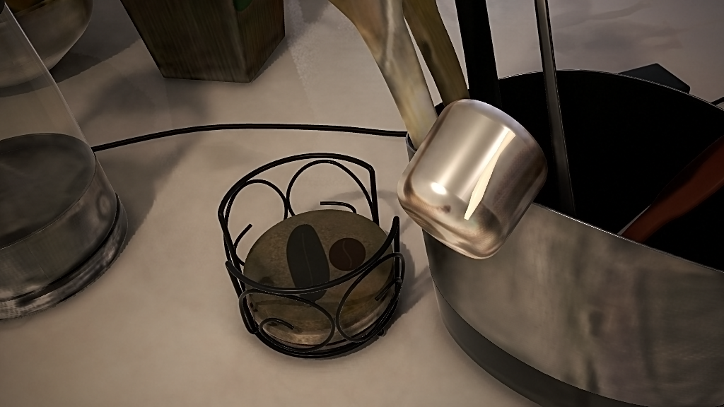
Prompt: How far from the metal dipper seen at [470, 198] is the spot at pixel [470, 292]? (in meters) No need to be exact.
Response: It comes to 0.14 metres.

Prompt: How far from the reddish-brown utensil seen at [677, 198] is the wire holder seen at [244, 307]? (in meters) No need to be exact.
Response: It comes to 0.26 metres.

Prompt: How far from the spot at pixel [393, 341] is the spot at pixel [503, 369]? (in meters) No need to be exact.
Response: It comes to 0.08 metres.

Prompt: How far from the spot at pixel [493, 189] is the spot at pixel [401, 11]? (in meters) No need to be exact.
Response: It comes to 0.10 metres.

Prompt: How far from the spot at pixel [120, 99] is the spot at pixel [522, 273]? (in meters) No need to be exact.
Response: It comes to 0.53 metres.

